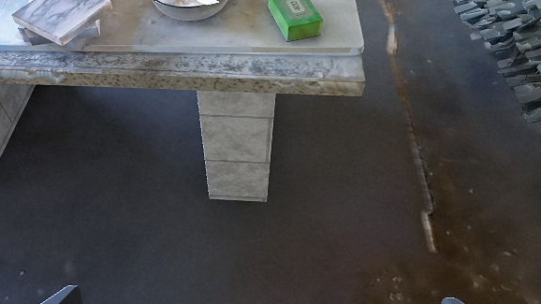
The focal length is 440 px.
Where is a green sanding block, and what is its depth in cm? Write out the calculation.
Pixel: (297, 24)
Edge pixels: (277, 23), (312, 4)
Size in the image = √((312 - 277)² + (23 - 4)²) = 40 px
Actual size ≈ 6.3 cm
Distance from the camera = focal length · actual size / size in the image = 440 · 6.3 / 40 = 69.3 cm
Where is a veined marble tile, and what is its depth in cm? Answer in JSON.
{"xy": [74, 12], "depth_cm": 63.3}
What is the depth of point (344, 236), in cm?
136.8
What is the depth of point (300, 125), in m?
1.649
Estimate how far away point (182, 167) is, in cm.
153.8
